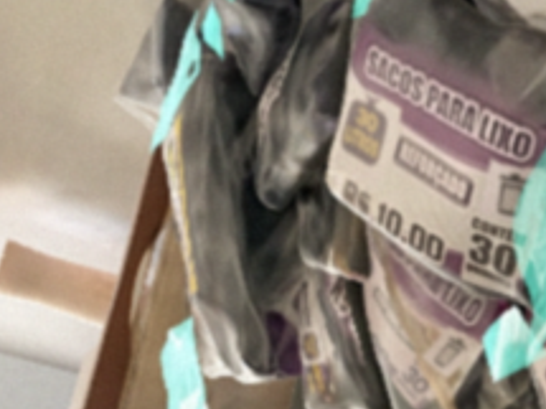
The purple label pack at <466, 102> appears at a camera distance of 0.392 m.
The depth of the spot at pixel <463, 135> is 0.396 m.
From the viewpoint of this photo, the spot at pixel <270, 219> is 0.630 m away.
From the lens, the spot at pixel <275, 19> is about 0.559 m away.
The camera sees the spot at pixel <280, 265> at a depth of 0.620 m.
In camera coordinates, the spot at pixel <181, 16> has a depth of 0.818 m.
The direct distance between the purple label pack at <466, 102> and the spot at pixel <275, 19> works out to 0.203 m.
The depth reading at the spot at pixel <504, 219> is 0.393 m.
